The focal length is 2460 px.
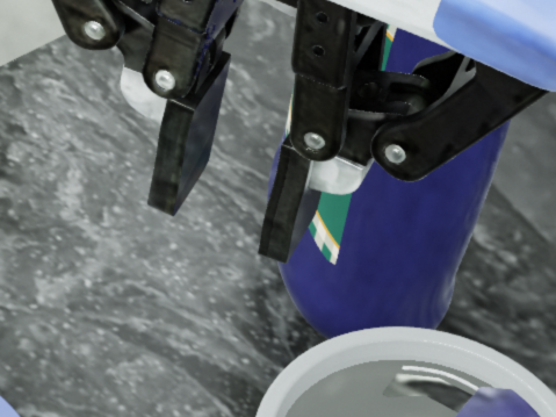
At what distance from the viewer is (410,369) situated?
0.660 m

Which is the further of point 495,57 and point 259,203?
point 259,203

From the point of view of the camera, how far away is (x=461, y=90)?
51.2cm

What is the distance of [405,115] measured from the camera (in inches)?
20.92

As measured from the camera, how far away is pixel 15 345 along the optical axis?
2.532ft

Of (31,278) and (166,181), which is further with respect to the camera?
(31,278)

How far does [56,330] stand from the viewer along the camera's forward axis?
0.778 meters

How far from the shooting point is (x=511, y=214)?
84.5cm

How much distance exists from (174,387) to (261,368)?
0.030 meters

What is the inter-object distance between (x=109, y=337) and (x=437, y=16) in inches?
16.04

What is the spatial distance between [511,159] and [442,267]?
0.420 ft

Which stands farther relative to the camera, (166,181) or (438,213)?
(438,213)

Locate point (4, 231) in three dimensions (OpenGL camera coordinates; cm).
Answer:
(-9.0, -0.8, -80.3)

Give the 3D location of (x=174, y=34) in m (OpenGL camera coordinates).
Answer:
(-0.022, 0.038, -0.533)

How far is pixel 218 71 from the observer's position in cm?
55.9

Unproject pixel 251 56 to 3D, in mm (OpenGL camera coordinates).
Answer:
(-10, 54, -878)

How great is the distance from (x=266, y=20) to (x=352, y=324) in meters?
0.162

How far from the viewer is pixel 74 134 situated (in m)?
0.838

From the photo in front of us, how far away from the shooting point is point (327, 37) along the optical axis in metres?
0.510

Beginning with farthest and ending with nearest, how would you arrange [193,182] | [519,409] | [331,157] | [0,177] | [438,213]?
[0,177], [438,213], [519,409], [193,182], [331,157]

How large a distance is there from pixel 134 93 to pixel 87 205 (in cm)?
26.2

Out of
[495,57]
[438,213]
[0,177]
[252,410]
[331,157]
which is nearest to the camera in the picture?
[495,57]

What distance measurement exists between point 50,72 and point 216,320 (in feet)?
0.397
